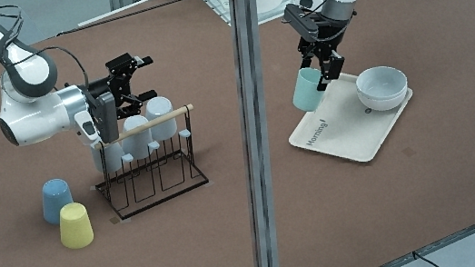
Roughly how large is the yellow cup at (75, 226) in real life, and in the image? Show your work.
Real span ~ 10.3 cm
Edge pixels: (74, 202), (77, 248)
Apparent span = sqrt((77 - 74)**2 + (248 - 202)**2) = 46 px
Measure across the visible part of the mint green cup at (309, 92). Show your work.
Real span ~ 10.3 cm
Edge pixels: (306, 111), (314, 69)
Apparent span = sqrt((314 - 306)**2 + (111 - 69)**2) = 43 px
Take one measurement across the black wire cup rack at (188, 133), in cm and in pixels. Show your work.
Real span ~ 24.4 cm
Edge pixels: (95, 187), (192, 146)
Apparent span = sqrt((192 - 95)**2 + (187 - 146)**2) = 105 px
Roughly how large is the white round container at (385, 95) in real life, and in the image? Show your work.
Real span ~ 12.0 cm
Edge pixels: (356, 88), (406, 88)
Apparent span = 406 - 356 = 50 px
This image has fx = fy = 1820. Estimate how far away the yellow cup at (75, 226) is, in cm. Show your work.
Distance from the camera = focal length * real span / apparent span = 1820 * 10.3 / 46 = 407.5 cm
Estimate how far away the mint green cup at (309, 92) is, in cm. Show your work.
Distance from the camera = focal length * real span / apparent span = 1820 * 10.3 / 43 = 436.0 cm
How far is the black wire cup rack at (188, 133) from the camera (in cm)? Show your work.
Distance from the camera = focal length * real span / apparent span = 1820 * 24.4 / 105 = 422.9 cm
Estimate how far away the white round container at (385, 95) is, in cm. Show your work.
Distance from the camera = focal length * real span / apparent span = 1820 * 12.0 / 50 = 436.8 cm
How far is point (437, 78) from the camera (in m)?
4.435
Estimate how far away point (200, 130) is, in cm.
435.9
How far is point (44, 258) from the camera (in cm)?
404.3
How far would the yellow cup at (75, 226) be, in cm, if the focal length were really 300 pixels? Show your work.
Distance from the camera = focal length * real span / apparent span = 300 * 10.3 / 46 = 67.2 cm
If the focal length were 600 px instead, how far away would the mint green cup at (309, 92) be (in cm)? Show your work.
Distance from the camera = focal length * real span / apparent span = 600 * 10.3 / 43 = 143.7 cm
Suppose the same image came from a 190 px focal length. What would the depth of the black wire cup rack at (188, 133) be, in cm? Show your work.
Distance from the camera = focal length * real span / apparent span = 190 * 24.4 / 105 = 44.2 cm
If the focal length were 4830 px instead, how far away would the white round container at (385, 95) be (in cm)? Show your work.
Distance from the camera = focal length * real span / apparent span = 4830 * 12.0 / 50 = 1159.2 cm
